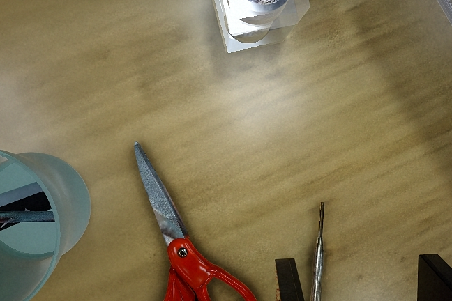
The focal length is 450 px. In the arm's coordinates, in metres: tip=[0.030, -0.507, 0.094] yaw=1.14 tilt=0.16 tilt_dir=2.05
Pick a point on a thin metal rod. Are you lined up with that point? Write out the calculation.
Thin metal rod: pixel (314, 290)
Spot straight below the gripper: (293, 219)
Gap right in the picture ≈ 0.011 m
Gap up in the picture ≈ -0.045 m
Picture right, in the arm's axes = (cos(yaw), sin(yaw)) = (cos(1.14), sin(1.14)) = (0.418, 0.909)
Picture up, in the arm's axes = (-sin(yaw), cos(yaw)) = (-0.909, 0.418)
Move = gap right * picture right + gap up * picture up = 0.011 * (0.418, 0.909) + (-0.045) * (-0.909, 0.418) = (0.046, -0.009) m
Goal = tip + move = (0.030, -0.507) + (0.046, -0.009) = (0.076, -0.516) m
Length of the move = sqrt(0.046^2 + (-0.009)^2) = 0.047 m
Lined up (within 0.02 m)? 0.047 >= 0.02, so no
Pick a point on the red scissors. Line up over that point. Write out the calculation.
Red scissors: pixel (169, 219)
Spot straight below the gripper: (293, 219)
Gap right in the picture ≈ -0.076 m
Gap up in the picture ≈ 0.006 m
Picture right, in the arm's axes = (cos(yaw), sin(yaw)) = (cos(1.14), sin(1.14)) = (0.418, 0.909)
Picture up, in the arm's axes = (-sin(yaw), cos(yaw)) = (-0.909, 0.418)
Move = gap right * picture right + gap up * picture up = -0.076 * (0.418, 0.909) + 0.006 * (-0.909, 0.418) = (-0.037, -0.067) m
Goal = tip + move = (0.030, -0.507) + (-0.037, -0.067) = (-0.007, -0.574) m
Length of the move = sqrt((-0.037)^2 + (-0.067)^2) = 0.077 m
Lined up before moving (within 0.02 m)? 0.077 >= 0.02, so no
